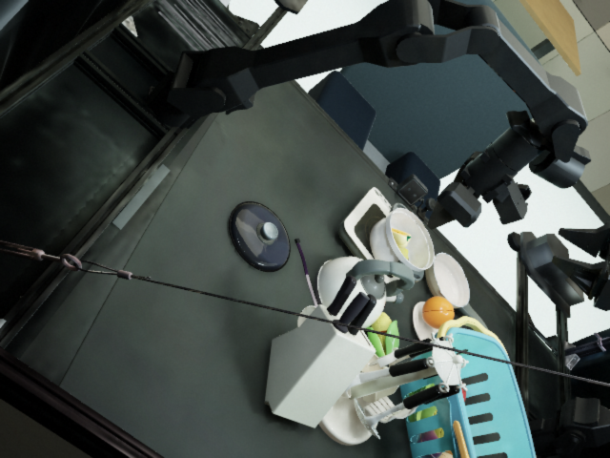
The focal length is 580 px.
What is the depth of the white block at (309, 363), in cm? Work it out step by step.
Physical span ≈ 13.6 cm
Endpoints: (271, 410), (337, 329)
Apparent span = √((337 - 271)² + (410 - 329)²) = 104 px
Depth = focal length · physical span / apparent span = 580 · 13.6 / 104 = 75.8 cm
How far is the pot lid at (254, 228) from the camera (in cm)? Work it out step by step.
Physical span ≈ 11.6 cm
Endpoints: (238, 204), (281, 268)
Apparent span = √((281 - 238)² + (268 - 204)²) = 77 px
Depth = focal length · physical span / apparent span = 580 · 11.6 / 77 = 87.4 cm
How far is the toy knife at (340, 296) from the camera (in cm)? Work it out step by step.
Physical span ≈ 5.5 cm
Endpoints: (331, 313), (353, 276)
Apparent span = √((353 - 331)² + (313 - 276)²) = 43 px
Depth = focal length · physical span / apparent span = 580 · 5.5 / 43 = 74.2 cm
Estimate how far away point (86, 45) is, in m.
0.780
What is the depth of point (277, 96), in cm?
106.5
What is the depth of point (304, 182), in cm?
101.0
